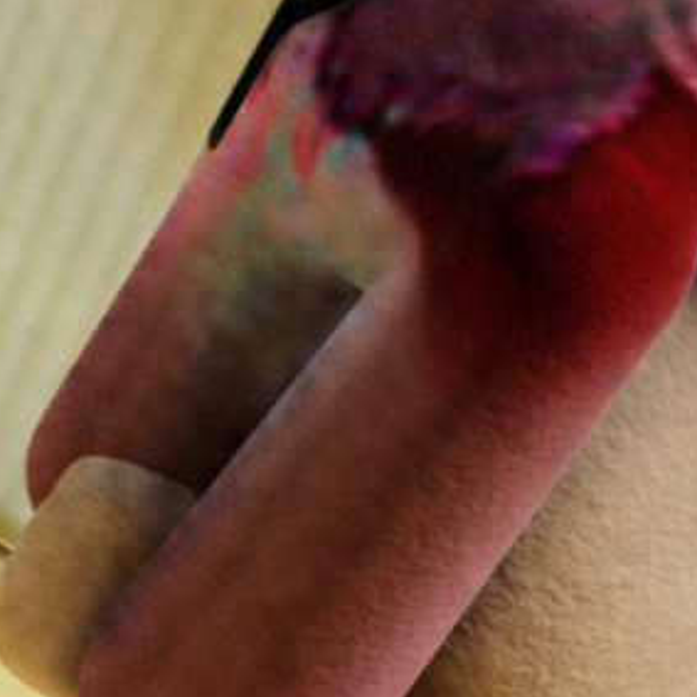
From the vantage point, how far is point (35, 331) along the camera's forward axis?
3.112 feet

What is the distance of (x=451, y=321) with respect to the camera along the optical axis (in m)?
0.562

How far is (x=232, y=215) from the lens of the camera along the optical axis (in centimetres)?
59.7

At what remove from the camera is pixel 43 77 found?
0.933m

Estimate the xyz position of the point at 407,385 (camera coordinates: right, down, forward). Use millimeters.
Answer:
(6, 4, 567)

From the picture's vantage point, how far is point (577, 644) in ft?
1.963

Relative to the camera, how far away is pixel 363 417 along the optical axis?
572mm

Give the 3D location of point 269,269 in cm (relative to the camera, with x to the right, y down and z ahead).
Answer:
(-0.8, -0.8, 59.7)

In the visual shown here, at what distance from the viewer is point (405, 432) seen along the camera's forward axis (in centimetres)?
56.9

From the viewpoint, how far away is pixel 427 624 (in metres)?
0.588

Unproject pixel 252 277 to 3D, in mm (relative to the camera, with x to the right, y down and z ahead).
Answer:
(-10, -8, 598)

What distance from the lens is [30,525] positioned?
622mm
